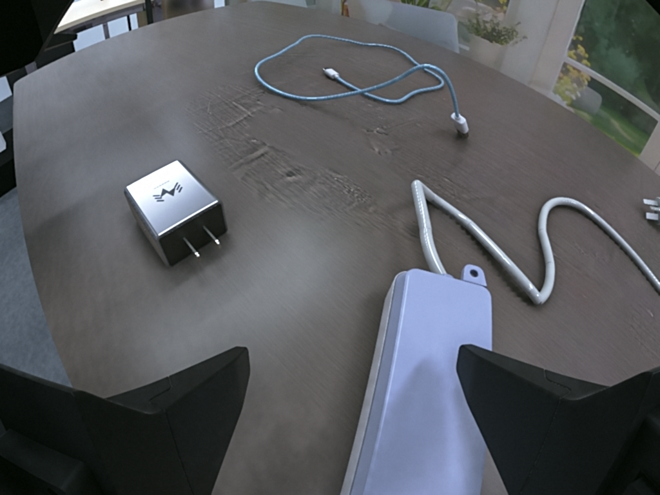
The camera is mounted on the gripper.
Prompt: Give me the range from the camera to the power strip cord @ (428, 243).
(A) 22.4 inches
(B) 9.8 inches
(C) 6.5 inches
(D) 14.8 inches
Response: (C)

Prompt: Compute the depth of the silver charger adapter @ (187, 203) in camera coordinates.
(A) 12.1 inches
(B) 6.5 inches
Response: (B)

Prompt: depth from camera for the spot at (113, 135)
(A) 6.6 inches
(B) 9.8 inches
Response: (B)

